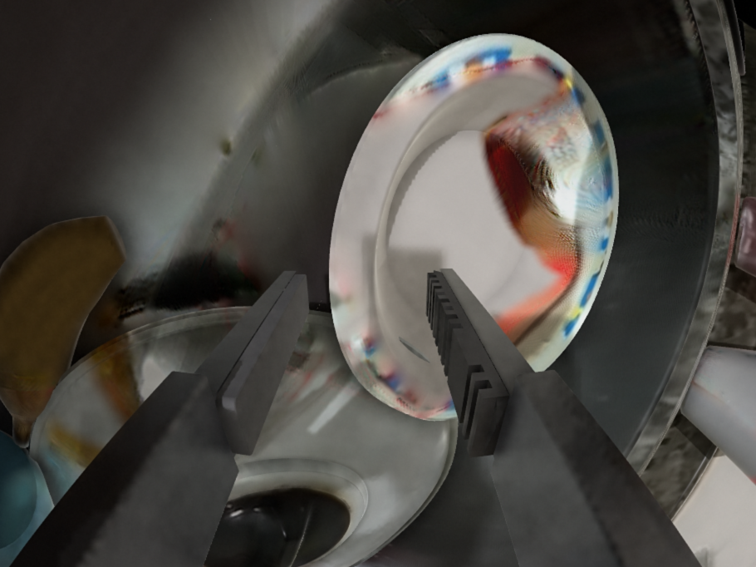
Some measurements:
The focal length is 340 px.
- Is pixel (174, 300) leftward or rightward of the gripper?
[A] right [B] left
- B
